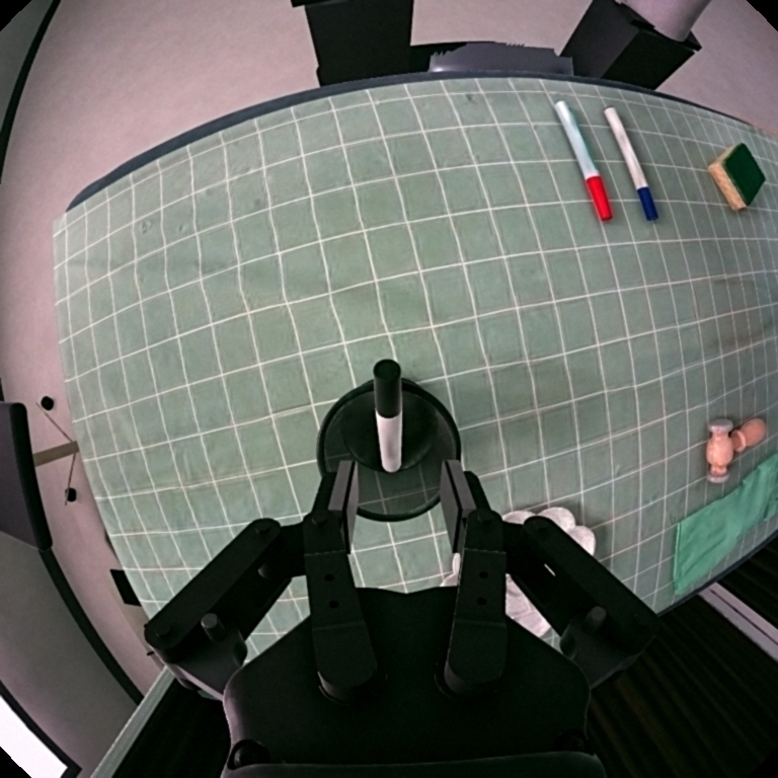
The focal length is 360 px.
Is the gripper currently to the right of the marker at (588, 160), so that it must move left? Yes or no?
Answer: no
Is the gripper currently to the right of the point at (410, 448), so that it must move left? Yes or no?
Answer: no
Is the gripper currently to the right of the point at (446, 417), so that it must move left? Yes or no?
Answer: no
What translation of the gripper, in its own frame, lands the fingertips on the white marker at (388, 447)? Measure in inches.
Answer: left by 0.2in, then down by 1.3in, then forward by 3.7in
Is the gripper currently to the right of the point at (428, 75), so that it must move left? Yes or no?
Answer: no
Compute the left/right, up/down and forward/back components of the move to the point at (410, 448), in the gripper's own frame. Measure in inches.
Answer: right by 0.6in, then down by 2.4in, then forward by 5.8in
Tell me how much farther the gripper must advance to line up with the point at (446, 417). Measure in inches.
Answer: 2.6in
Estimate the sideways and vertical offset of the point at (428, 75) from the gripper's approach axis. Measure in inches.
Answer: right by 1.4in, then up by 12.1in
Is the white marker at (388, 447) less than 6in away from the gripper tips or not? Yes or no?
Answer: yes
